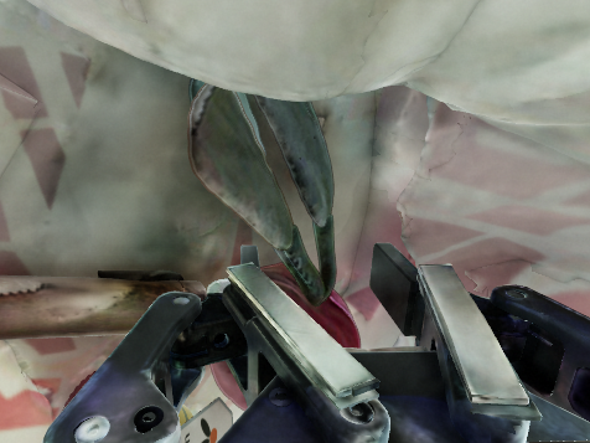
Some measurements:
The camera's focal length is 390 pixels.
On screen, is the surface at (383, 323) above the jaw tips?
no
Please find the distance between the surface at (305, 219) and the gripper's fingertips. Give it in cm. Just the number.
6.4
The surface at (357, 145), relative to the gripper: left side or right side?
right
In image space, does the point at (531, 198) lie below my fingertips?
no
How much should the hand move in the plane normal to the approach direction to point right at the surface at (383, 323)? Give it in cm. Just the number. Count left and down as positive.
[-6.1, 7.1]
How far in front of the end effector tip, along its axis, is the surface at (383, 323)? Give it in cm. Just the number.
5.7
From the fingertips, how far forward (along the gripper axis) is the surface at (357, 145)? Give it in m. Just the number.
0.079
